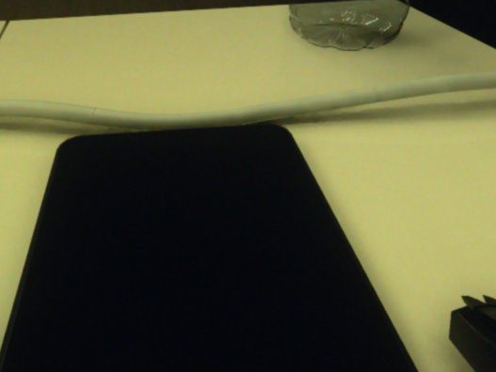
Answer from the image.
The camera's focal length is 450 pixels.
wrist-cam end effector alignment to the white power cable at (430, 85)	right 92 mm, up 45 mm
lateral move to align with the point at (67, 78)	left 73 mm
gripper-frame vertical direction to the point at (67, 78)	up
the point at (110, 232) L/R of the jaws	left
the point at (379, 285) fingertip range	52 mm
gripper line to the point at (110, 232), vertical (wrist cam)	up 7 mm
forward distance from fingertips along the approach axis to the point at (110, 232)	32 mm
